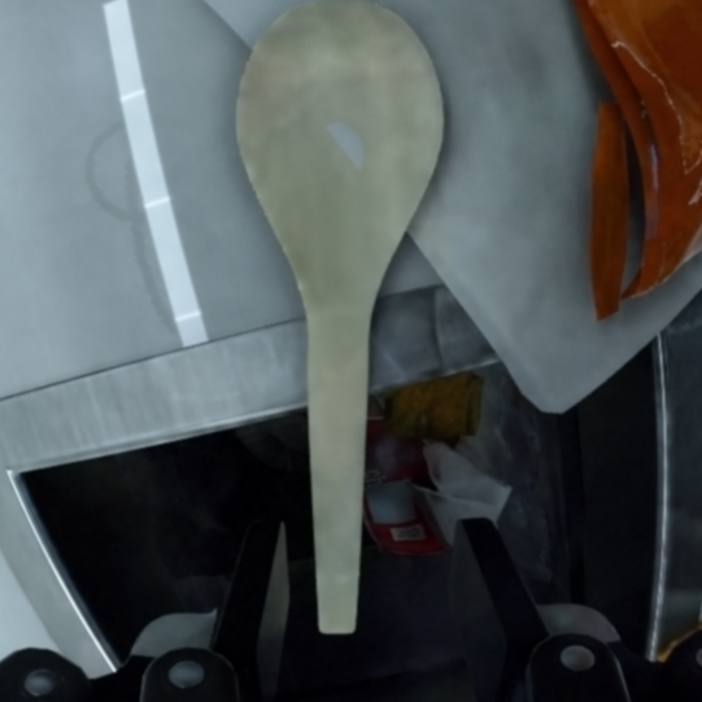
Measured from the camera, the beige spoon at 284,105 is 8.7 centimetres away.
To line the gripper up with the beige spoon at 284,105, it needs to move 1.6 centimetres to the left.
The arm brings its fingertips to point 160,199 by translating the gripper 4.1 centimetres to the left, 7.1 centimetres up and 1.0 centimetres forward.
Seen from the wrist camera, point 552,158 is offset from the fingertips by 3.6 centimetres to the right.
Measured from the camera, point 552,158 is 9.1 centimetres away.
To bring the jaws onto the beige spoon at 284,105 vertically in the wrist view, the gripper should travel 8.8 centimetres up.
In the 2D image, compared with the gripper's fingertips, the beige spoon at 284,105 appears higher.
